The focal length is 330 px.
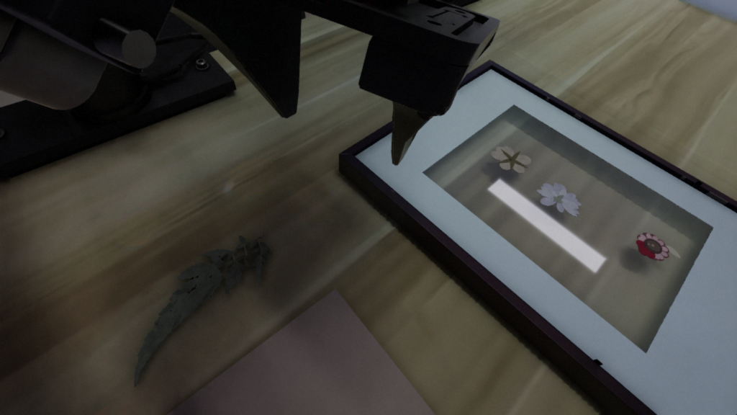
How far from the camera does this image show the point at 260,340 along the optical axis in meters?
0.216

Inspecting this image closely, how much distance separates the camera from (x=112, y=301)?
0.223 meters

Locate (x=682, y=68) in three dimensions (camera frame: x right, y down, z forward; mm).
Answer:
(425, -188, 446)

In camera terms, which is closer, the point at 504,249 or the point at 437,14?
the point at 437,14

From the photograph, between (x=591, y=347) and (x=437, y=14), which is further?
(x=591, y=347)

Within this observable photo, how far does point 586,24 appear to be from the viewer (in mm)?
493

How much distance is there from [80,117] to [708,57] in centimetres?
76.2

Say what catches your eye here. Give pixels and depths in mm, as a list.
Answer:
- clear flat panel [554,241]: 255 mm
- pressed fern leaf [204,271]: 237 mm
- white pressed flower [555,192]: 280 mm
- red pink flower [652,250]: 254 mm
- pressed star flower [514,164]: 294 mm

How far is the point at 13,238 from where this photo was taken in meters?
0.242

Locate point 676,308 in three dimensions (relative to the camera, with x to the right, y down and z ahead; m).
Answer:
(0.214, 0.070, 0.230)

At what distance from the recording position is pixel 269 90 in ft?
0.562

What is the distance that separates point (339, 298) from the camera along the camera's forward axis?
233mm

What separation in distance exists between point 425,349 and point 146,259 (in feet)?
0.687

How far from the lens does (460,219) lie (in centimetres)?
25.7

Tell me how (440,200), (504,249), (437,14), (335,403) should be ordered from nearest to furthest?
1. (437,14)
2. (335,403)
3. (504,249)
4. (440,200)

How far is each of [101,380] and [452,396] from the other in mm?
213

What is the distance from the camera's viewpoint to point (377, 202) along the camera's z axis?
278mm

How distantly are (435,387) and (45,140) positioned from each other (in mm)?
359
